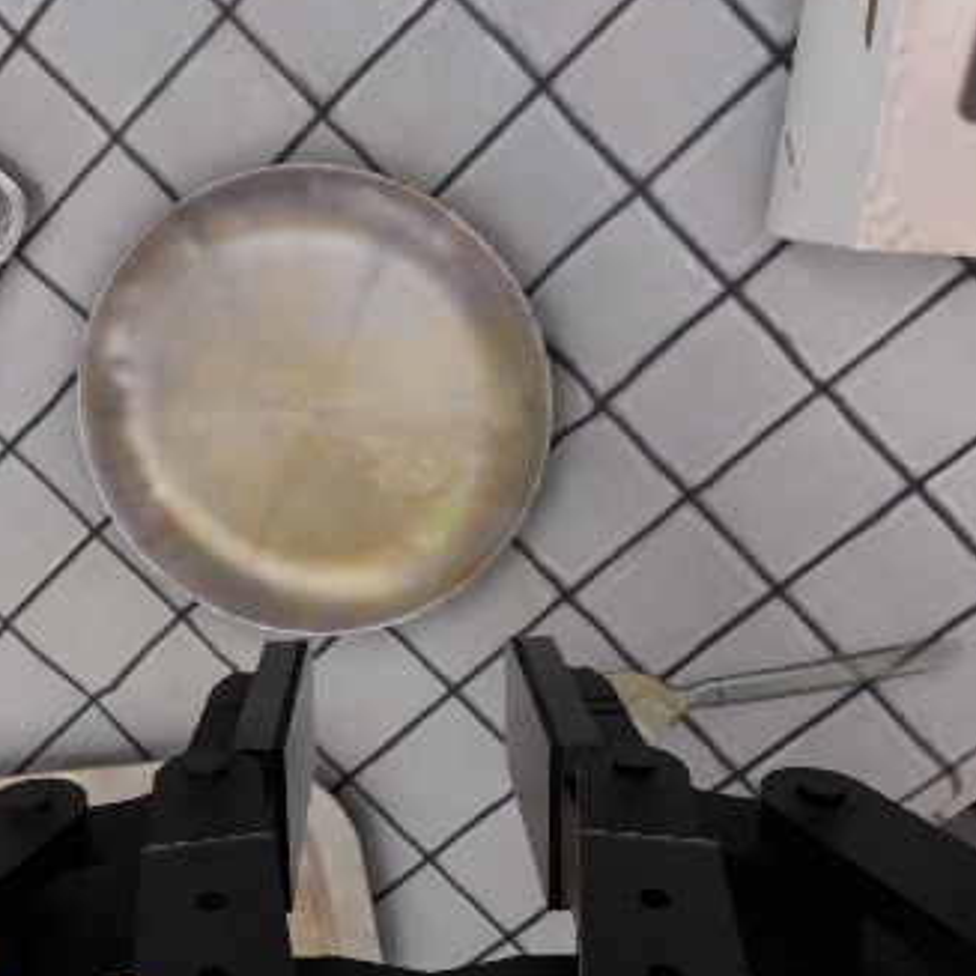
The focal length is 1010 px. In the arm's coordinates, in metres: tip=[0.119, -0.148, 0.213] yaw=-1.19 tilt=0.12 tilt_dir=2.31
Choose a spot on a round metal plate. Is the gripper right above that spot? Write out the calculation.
Round metal plate: pixel (365, 449)
Spot straight below the gripper: (451, 457)
Offset right in the picture: about -0.026 m
Offset up in the picture: about 0.002 m
Picture right, in the arm's axes = (cos(yaw), sin(yaw)) = (cos(-1.19), sin(-1.19)) = (0.372, -0.928)
Picture up, in the arm's axes = (-sin(yaw), cos(yaw)) = (0.928, 0.372)
Move = offset right * picture right + offset up * picture up = -0.026 * (0.372, -0.928) + 0.002 * (0.928, 0.372) = (-0.008, 0.025) m
Goal = tip + move = (0.119, -0.148) + (-0.008, 0.025) = (0.111, -0.123) m
Distance to move = sqrt((-0.008)^2 + 0.025^2) = 0.026 m
Lined up (within 0.02 m)? 0.026 >= 0.02, so no
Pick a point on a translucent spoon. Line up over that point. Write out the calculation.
Translucent spoon: pixel (801, 679)
Spot straight below the gripper: (451, 457)
Offset right in the picture: about 0.102 m
Offset up in the picture: about -0.067 m
Picture right, in the arm's axes = (cos(yaw), sin(yaw)) = (cos(-1.19), sin(-1.19)) = (0.372, -0.928)
Picture up, in the arm's axes = (-sin(yaw), cos(yaw)) = (0.928, 0.372)
Move = offset right * picture right + offset up * picture up = 0.102 * (0.372, -0.928) + (-0.067) * (0.928, 0.372) = (-0.024, -0.120) m
Goal = tip + move = (0.119, -0.148) + (-0.024, -0.120) = (0.095, -0.268) m
Distance to move = sqrt((-0.024)^2 + (-0.120)^2) = 0.122 m
Lined up before moving (within 0.02 m)? 0.122 >= 0.02, so no
